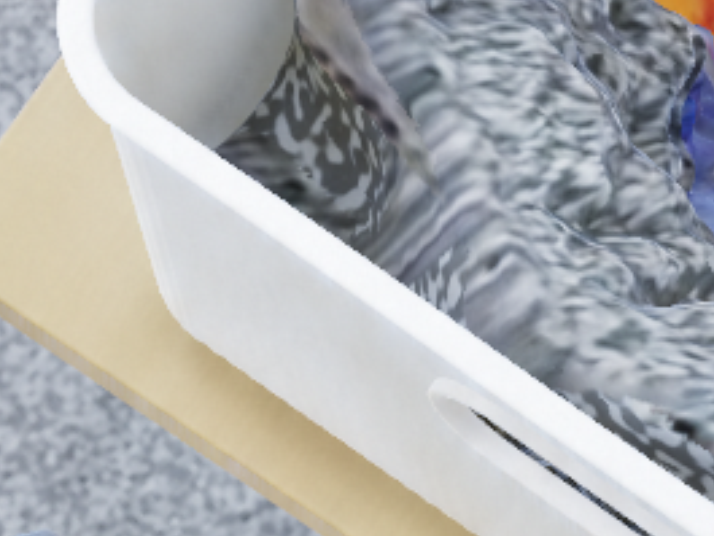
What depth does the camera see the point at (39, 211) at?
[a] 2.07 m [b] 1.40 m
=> b
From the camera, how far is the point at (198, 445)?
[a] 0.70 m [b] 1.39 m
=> b
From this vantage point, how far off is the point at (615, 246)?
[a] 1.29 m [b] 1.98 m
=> a
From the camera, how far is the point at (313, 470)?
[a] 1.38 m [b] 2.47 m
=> a
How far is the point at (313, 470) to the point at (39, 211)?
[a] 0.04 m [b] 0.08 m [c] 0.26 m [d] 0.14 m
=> b
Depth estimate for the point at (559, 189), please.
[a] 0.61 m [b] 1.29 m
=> b
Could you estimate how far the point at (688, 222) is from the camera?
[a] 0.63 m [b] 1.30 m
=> b
